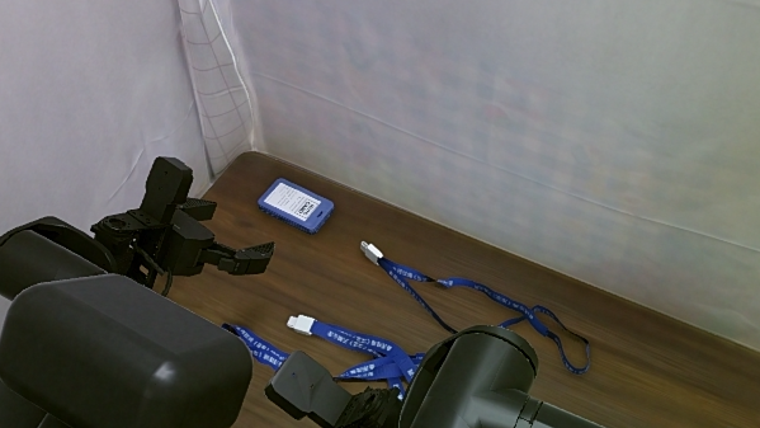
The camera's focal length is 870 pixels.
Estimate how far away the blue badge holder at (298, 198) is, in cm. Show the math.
Real size ≈ 11.1 cm
Opposite edges: (267, 189), (324, 218)
Size in pixels = √((324 − 267)² + (218 − 189)²) = 64 px
Distance = focal length × real size ÷ size in pixels = 870 × 11.1 ÷ 64 = 150.9 cm
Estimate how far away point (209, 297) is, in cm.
131.7
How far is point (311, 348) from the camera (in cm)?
126.6
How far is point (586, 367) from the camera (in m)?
1.249
